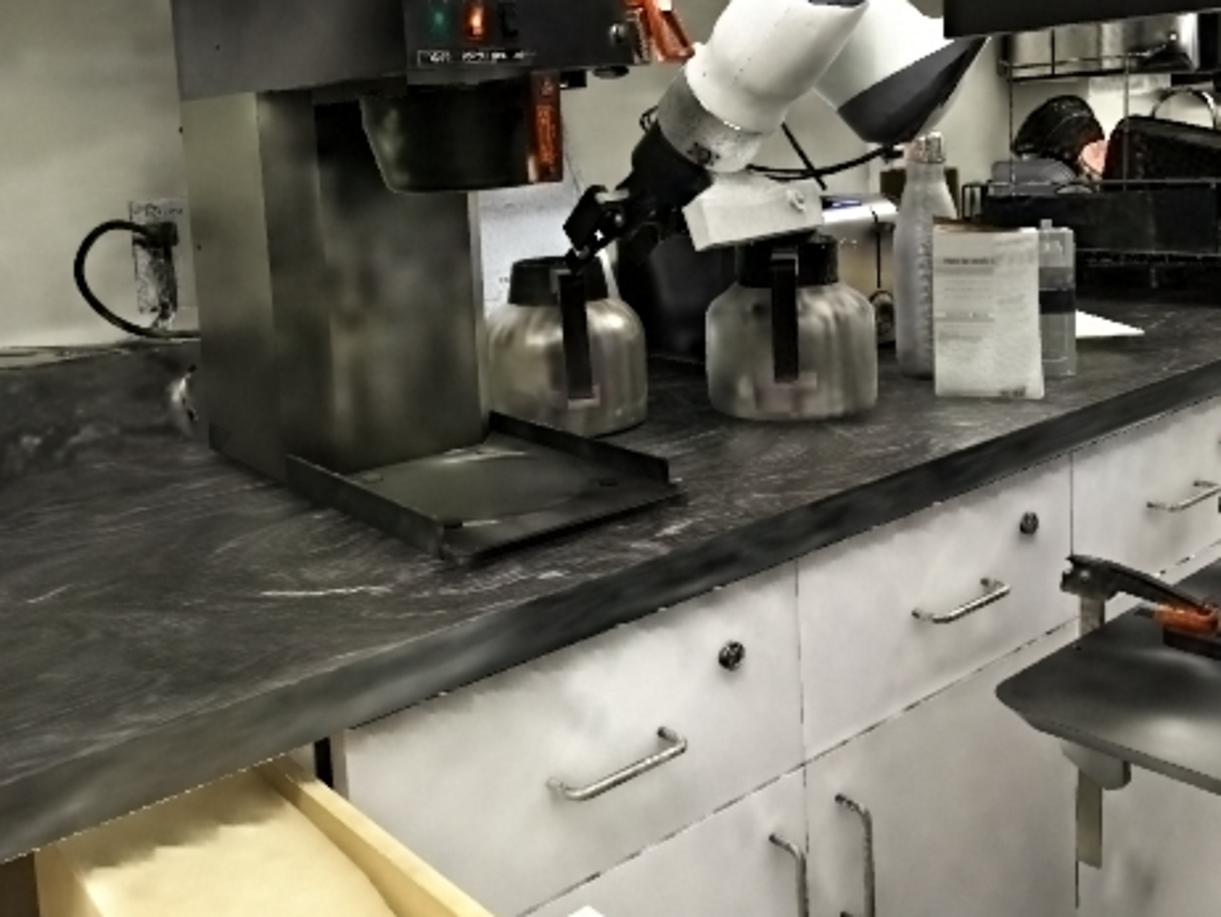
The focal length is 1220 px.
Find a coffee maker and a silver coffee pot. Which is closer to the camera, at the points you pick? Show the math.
Coffee maker: pixel (471, 40), depth ≈ 82.8 cm
Silver coffee pot: pixel (759, 366), depth ≈ 115.7 cm
Comparison: 82.8 < 115.7
Closer to the camera: coffee maker
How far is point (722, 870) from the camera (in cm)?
89.9
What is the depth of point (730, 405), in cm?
118.9
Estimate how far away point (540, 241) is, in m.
1.45
